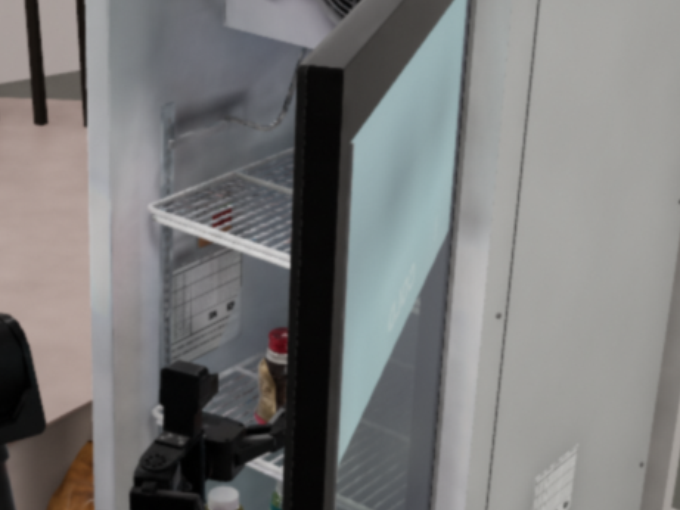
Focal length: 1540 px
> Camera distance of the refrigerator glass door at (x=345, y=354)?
Around 3.3 feet
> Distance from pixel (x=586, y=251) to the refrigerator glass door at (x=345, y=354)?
Around 2.4 feet
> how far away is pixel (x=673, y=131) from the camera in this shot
Around 5.8 feet
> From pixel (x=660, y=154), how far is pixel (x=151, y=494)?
Around 2.3 feet
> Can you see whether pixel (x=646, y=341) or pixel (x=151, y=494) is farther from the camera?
Pixel (x=646, y=341)
